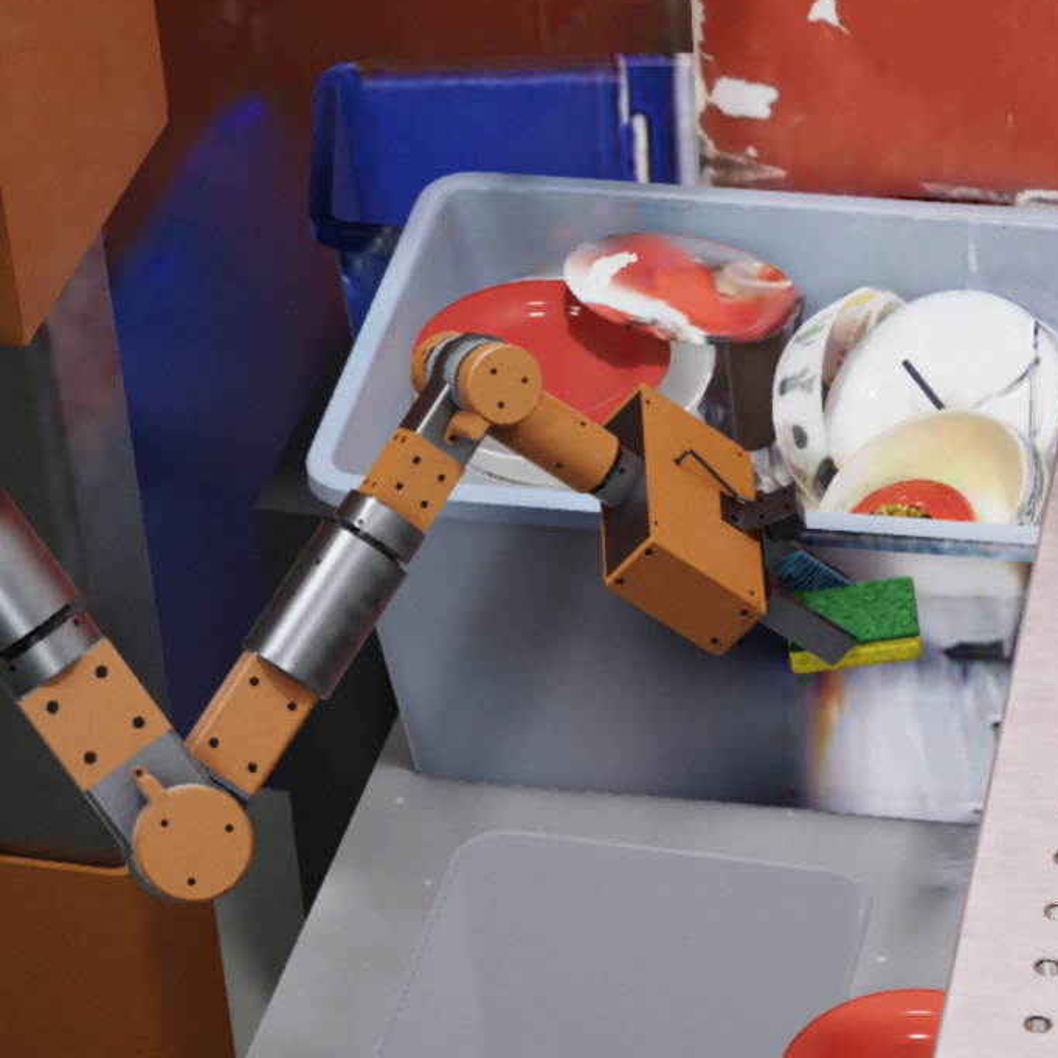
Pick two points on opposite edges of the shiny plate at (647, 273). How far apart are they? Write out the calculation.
Actual size ≈ 17.7 cm
Opposite edges: (564, 264), (798, 311)
Size in the image = √((798 - 564)² + (311 - 264)²) = 239 px
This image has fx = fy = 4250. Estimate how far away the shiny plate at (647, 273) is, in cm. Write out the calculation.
Distance from the camera = focal length × actual size / size in the image = 4250 × 17.7 / 239 = 314.7 cm
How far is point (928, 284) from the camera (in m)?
3.231
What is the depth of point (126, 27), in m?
2.695
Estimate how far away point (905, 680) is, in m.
2.990
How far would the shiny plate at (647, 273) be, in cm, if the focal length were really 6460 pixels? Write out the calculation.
Distance from the camera = focal length × actual size / size in the image = 6460 × 17.7 / 239 = 478.4 cm
